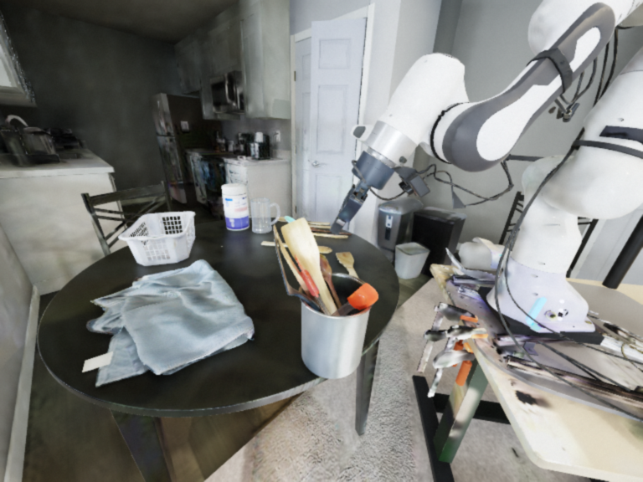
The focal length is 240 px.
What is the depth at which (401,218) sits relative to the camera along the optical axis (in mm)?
2211

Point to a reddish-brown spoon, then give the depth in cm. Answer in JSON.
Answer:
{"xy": [324, 269], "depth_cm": 51.7}

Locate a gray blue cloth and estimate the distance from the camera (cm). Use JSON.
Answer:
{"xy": [156, 333], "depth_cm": 53.5}

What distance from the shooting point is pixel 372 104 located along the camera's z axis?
2.08m

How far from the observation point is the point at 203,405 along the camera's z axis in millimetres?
414

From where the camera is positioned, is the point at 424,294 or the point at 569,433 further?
the point at 424,294

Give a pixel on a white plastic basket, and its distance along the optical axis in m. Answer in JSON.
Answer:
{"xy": [155, 247], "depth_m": 0.963}

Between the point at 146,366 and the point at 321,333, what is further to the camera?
the point at 146,366

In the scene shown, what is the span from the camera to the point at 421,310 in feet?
6.02

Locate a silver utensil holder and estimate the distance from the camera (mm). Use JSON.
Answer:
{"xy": [334, 348], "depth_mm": 432}

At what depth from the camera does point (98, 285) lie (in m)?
0.72

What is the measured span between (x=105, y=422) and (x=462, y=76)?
5.652ft

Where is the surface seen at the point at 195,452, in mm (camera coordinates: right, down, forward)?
(-508, 852, 973)

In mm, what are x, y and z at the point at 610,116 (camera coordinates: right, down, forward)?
(534, -229, 445)

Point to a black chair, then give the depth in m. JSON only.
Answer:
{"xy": [86, 198], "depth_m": 1.185}

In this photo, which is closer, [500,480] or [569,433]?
[569,433]

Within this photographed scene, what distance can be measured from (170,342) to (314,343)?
0.32m

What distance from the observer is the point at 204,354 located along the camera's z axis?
1.586 feet

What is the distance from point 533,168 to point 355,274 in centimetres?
54.4

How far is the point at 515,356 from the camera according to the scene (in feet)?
1.81

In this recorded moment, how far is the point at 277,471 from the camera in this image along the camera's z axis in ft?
3.02

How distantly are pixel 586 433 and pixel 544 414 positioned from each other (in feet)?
0.19
